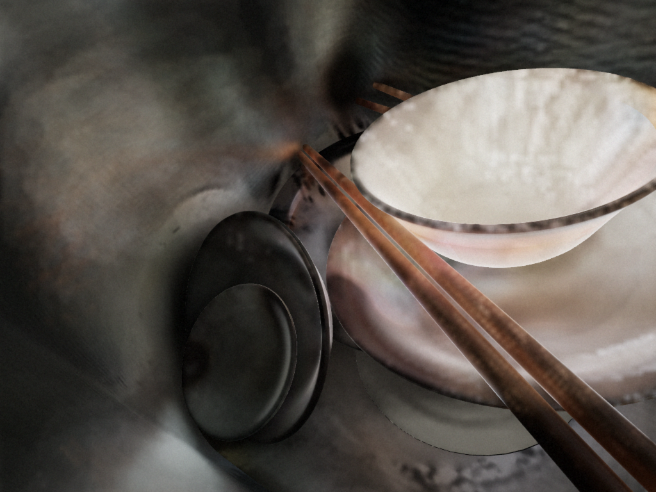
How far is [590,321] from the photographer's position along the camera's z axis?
0.477 feet

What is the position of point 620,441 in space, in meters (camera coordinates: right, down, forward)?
(0.063, 0.042, 0.090)

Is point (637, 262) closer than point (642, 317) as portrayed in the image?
No

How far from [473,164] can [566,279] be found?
0.242 ft

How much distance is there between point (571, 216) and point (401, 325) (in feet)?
0.24

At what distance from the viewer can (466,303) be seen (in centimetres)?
13.2

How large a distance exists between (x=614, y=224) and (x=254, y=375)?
0.17m

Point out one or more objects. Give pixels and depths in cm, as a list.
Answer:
- small dark dish [239, 389]: 18.5 cm
- chopstick [640, 460]: 8.6 cm
- small white bowl [466, 163]: 20.9 cm

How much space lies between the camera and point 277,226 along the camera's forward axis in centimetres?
16.4

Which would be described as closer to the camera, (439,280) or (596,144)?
(439,280)

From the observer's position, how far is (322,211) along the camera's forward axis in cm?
25.0

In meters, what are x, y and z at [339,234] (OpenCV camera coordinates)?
(0.005, -0.006, 0.201)

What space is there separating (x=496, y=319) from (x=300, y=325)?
8.6 cm

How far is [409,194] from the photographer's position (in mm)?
195

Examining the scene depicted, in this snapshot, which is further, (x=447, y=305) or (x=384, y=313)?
(x=384, y=313)

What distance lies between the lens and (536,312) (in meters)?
0.16

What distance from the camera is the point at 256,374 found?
18.3 cm

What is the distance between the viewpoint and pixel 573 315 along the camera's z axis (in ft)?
0.49
